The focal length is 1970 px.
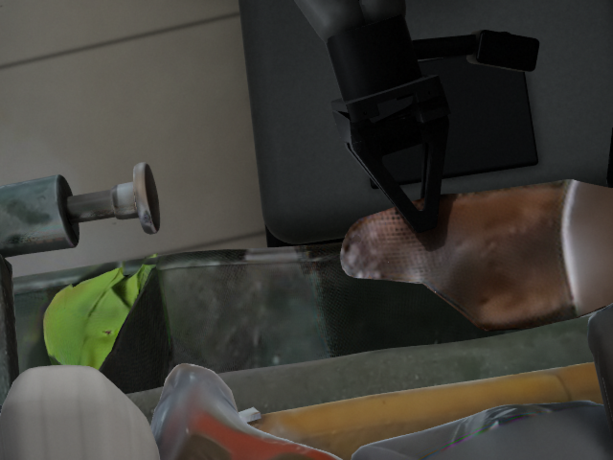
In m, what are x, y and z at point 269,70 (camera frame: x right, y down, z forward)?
(-0.045, -0.194, 2.399)

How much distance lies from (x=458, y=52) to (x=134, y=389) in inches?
16.94

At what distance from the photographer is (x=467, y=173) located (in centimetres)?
232.6

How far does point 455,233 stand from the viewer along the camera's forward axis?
53.73 inches

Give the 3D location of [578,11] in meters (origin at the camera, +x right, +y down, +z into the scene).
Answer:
(0.327, -0.261, 2.365)

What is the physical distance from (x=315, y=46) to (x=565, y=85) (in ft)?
1.005

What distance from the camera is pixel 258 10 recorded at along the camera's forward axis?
2.423 meters

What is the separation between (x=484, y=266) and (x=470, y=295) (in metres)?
0.022

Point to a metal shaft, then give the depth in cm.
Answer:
(86, 206), 130.2 cm

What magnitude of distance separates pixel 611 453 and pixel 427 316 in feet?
2.339

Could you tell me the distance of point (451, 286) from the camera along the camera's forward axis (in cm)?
136.9

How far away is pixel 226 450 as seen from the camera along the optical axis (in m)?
1.110

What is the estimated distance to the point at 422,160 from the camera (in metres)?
1.369

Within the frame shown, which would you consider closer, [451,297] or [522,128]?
[451,297]

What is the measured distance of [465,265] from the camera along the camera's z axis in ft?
4.479

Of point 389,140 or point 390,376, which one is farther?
point 389,140

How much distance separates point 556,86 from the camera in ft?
7.690

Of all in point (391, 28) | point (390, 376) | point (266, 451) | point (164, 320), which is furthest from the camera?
point (164, 320)
